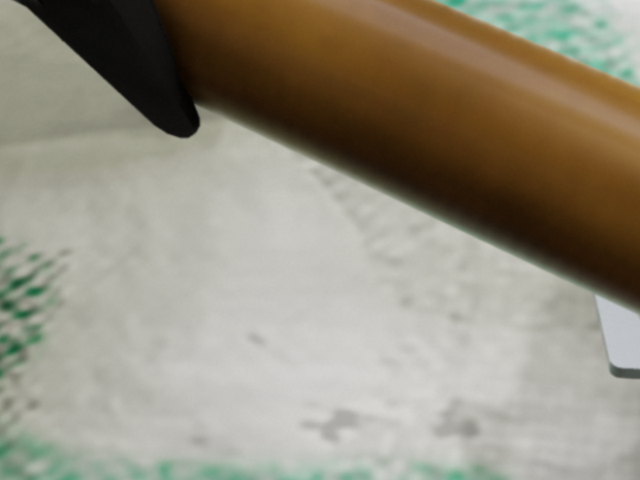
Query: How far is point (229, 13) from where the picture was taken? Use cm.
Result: 38.4 centimeters
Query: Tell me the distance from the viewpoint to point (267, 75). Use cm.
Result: 38.2 centimeters
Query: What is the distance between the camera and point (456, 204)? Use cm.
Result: 37.4 centimeters
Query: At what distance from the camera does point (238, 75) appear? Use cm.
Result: 38.4 centimeters
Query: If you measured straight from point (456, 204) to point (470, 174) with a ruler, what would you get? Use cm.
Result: 0.5 centimeters
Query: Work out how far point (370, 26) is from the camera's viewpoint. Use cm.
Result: 37.8 centimeters
